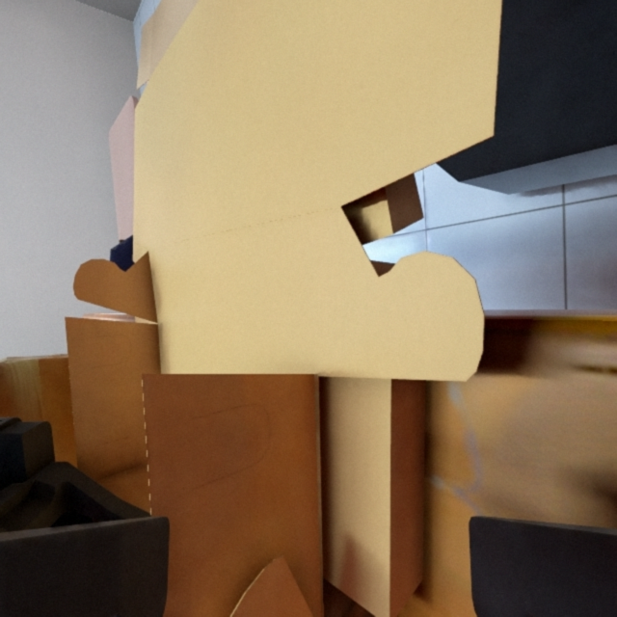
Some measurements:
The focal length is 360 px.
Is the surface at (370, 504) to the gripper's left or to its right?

right

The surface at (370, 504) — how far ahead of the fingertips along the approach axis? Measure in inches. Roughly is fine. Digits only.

2

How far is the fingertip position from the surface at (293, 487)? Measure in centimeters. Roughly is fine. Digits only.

5

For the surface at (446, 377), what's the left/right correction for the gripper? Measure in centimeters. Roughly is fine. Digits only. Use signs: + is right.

+3

